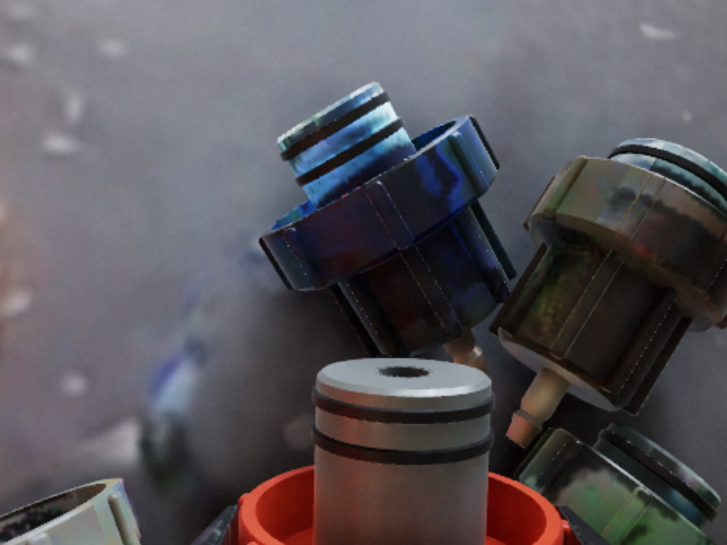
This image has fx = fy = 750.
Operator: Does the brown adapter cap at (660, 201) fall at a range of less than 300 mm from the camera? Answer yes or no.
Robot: yes
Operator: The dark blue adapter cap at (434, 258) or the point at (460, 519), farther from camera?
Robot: dark blue adapter cap at (434, 258)
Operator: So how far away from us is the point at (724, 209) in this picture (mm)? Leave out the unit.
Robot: 186
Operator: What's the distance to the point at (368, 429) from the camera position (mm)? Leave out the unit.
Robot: 127
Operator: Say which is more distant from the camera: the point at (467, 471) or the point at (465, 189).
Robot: point at (465, 189)
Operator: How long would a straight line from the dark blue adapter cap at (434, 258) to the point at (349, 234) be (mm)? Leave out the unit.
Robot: 23
